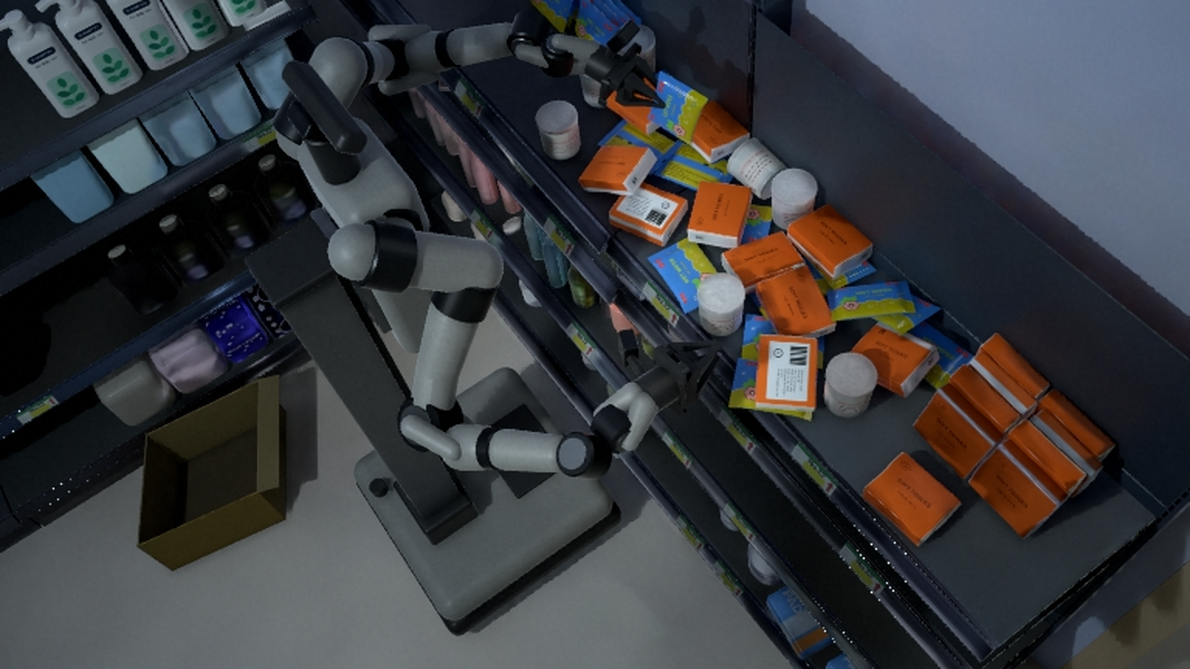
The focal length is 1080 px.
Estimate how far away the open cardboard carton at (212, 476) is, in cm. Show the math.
True size ≈ 39.4 cm
Opposite edges: (139, 510), (286, 443)
Apparent size = √((286 − 139)² + (510 − 443)²) = 162 px
Depth = focal length × true size / apparent size = 1080 × 39.4 / 162 = 262.7 cm
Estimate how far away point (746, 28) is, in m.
1.708
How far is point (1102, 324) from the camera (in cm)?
139.2
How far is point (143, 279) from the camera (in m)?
2.512
